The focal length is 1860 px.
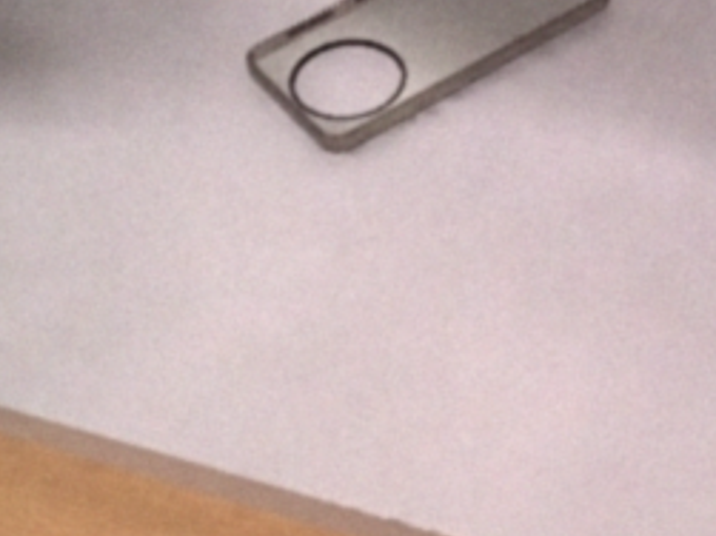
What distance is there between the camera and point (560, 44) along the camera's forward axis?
2.780ft

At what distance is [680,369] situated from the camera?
2.359ft

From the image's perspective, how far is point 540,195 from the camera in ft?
2.582

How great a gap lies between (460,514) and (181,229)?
190 mm

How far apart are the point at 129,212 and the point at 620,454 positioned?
243 millimetres

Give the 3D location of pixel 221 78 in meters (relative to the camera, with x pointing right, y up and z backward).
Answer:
(-0.062, 0.086, -0.855)

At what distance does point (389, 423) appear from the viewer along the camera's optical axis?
71.7cm

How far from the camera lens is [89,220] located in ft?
2.639

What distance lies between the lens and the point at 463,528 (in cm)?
68.2

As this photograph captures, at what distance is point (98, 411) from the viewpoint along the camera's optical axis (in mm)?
736

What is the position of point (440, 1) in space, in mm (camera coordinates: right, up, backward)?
(39, 125, -871)

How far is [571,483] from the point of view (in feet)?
2.263

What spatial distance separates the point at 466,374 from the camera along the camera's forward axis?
0.728m

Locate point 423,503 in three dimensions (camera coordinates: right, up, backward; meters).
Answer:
(0.024, -0.087, -0.691)

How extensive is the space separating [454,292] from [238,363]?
0.302 feet
